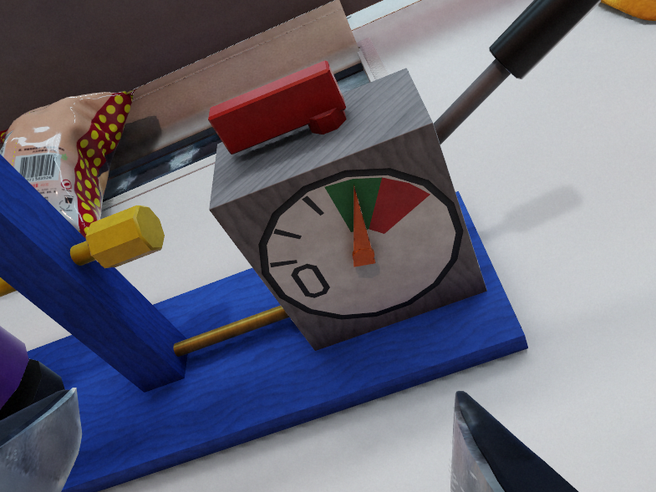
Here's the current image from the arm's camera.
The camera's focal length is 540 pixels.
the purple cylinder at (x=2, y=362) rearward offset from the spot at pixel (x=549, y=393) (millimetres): 67
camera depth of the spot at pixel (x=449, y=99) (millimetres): 425
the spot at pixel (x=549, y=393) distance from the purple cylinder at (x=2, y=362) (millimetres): 283
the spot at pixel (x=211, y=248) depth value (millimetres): 414
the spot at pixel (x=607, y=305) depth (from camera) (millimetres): 255
